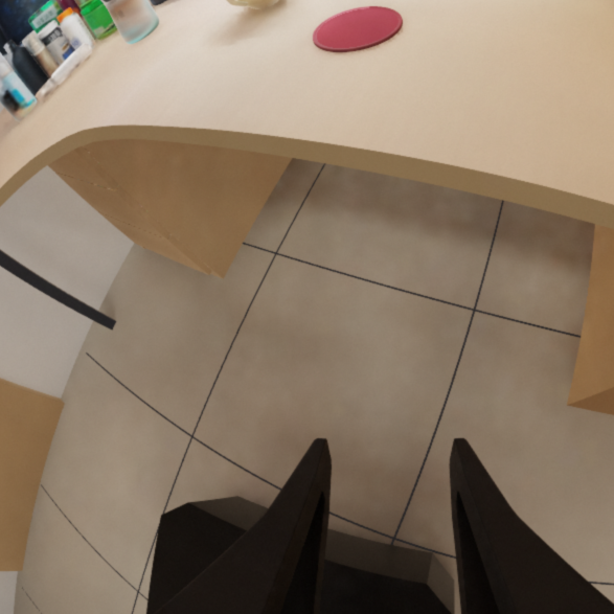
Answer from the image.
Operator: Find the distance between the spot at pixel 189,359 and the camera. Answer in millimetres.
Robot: It's about 1135 millimetres away.
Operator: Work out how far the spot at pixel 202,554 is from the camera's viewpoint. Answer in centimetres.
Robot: About 67.1 centimetres from the camera.
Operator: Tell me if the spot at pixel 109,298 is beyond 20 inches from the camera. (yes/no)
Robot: yes
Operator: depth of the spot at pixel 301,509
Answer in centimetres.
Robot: Estimated at 7.6 centimetres.
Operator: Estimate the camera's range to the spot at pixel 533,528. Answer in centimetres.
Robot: 66.9 centimetres or so.
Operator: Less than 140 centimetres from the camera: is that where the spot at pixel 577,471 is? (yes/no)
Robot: yes
